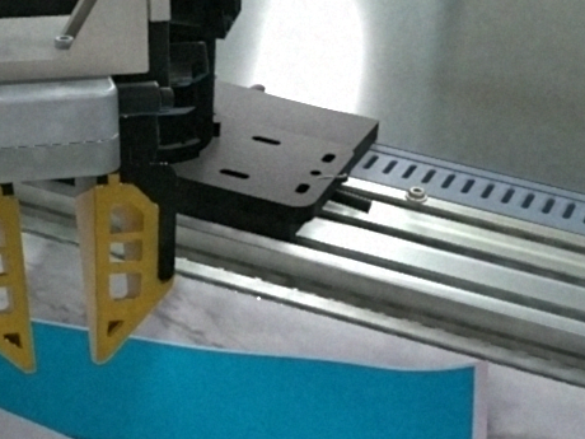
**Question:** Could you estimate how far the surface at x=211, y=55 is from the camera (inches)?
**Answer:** 25.8 inches

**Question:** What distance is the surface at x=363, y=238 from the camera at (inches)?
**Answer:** 25.8 inches

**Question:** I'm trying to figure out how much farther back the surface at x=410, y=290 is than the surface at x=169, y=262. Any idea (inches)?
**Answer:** 7.5 inches

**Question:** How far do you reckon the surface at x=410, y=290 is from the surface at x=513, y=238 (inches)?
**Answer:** 3.0 inches

